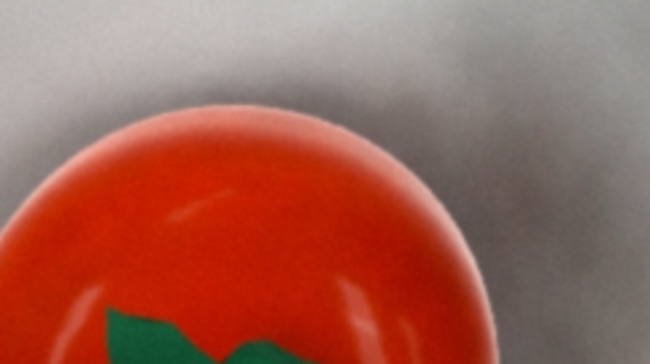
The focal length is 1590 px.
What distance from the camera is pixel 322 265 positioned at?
0.520 feet

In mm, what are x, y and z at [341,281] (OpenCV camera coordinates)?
(2, 10, 159)

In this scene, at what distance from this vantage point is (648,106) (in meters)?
0.194

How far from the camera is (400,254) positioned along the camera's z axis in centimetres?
16.2

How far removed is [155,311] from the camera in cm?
15.9

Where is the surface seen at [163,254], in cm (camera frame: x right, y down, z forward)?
(-1.6, 0.7, 15.8)

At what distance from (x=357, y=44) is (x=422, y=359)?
0.155ft

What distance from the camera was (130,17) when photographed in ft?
0.633

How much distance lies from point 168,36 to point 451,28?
0.034 meters

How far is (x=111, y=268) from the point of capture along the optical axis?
15.9 centimetres

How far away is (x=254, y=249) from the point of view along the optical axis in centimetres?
15.8

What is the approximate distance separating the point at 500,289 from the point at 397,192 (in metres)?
0.039

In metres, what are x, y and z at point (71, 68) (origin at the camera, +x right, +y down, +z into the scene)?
(-0.031, -0.014, 0.195)

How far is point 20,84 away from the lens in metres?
0.196

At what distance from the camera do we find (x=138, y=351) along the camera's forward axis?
15.9cm
